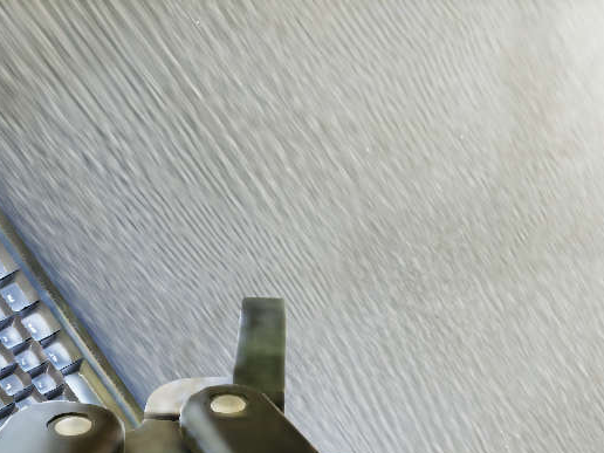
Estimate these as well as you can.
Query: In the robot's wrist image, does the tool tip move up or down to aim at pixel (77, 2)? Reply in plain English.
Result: Head up to aim at pixel (77, 2).
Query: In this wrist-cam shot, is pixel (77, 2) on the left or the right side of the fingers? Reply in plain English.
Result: From what I can see, left.
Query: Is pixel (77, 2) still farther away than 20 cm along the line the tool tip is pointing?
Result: yes
